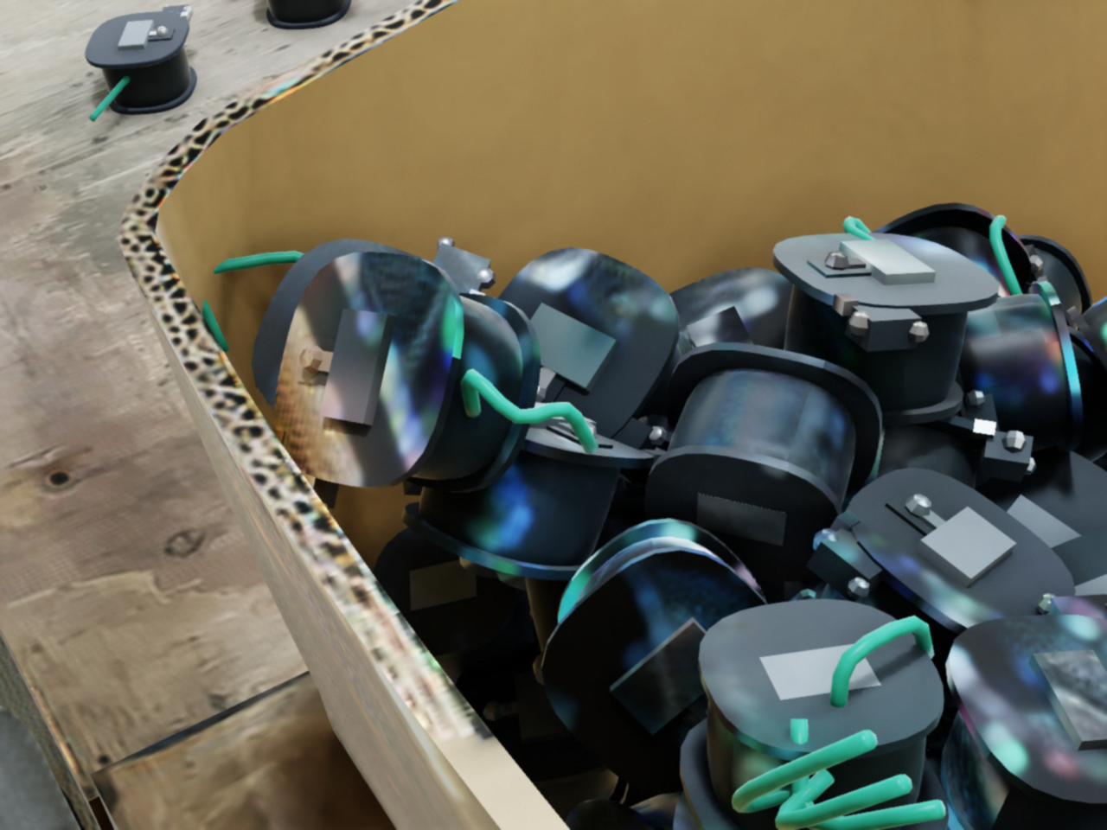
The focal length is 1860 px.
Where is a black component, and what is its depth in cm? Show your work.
Pixel: (133, 79)
Endpoints: (93, 66), (187, 59)
Size in the image = √((187 - 93)² + (66 - 59)²) = 94 px
True size ≈ 3.3 cm
Depth = focal length · true size / size in the image = 1860 · 3.3 / 94 = 65.3 cm
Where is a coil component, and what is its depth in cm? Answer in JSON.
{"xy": [918, 338], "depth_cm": 29.0}
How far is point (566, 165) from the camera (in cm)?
36.7
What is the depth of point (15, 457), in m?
0.518
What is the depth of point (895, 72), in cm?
39.6
